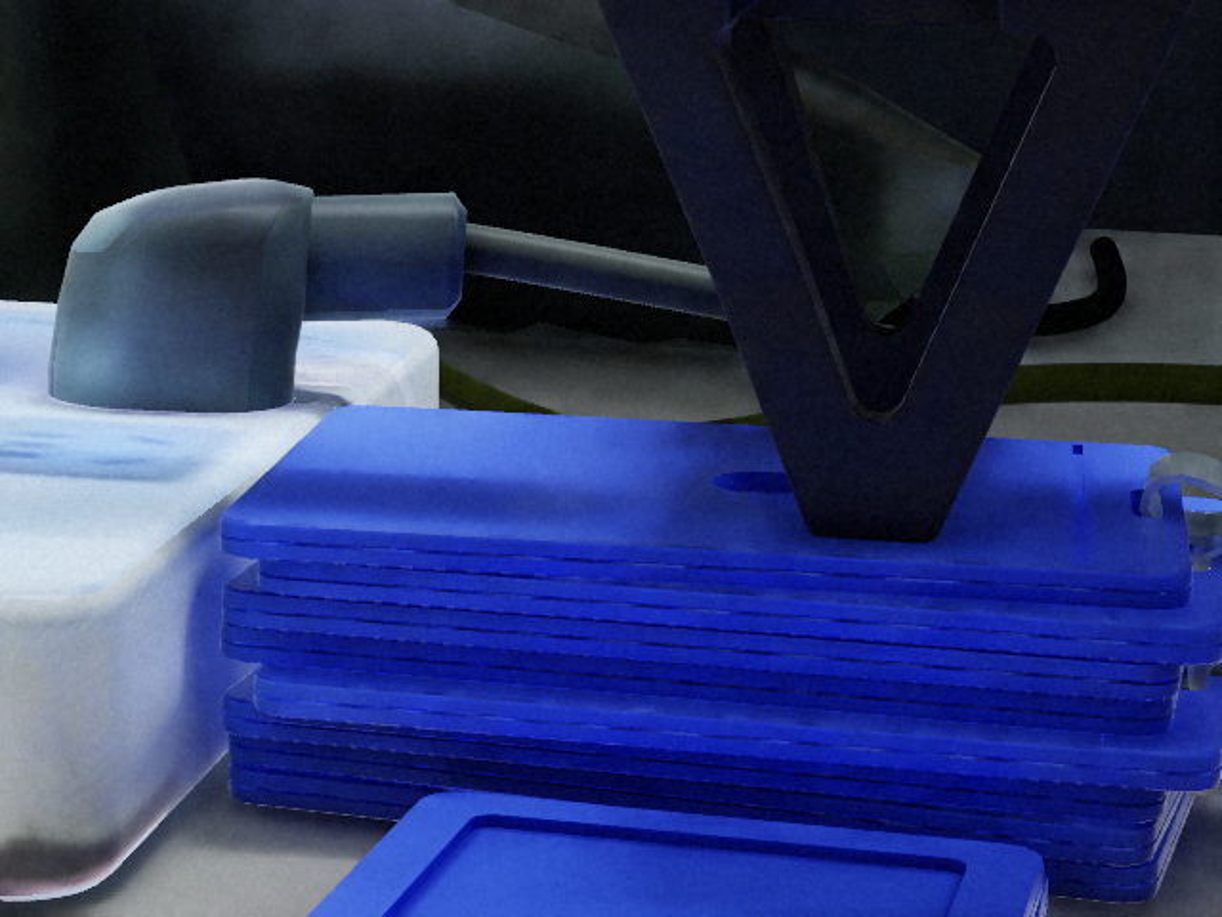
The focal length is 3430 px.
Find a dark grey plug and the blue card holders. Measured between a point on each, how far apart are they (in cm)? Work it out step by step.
Dark grey plug: at (222, 255), depth ≈ 46.0 cm
Blue card holders: at (1089, 532), depth ≈ 39.3 cm
Gap in the image plane ≈ 11.3 cm
Depth gap = 46.0 - 39.3 = 6.7 cm
Straight-line distance = √(gap in the image plane² + depth gap²) = √(11.3² + 6.7²) = 13.1 cm
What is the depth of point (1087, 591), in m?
0.376
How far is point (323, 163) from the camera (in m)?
0.702
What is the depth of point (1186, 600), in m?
0.377
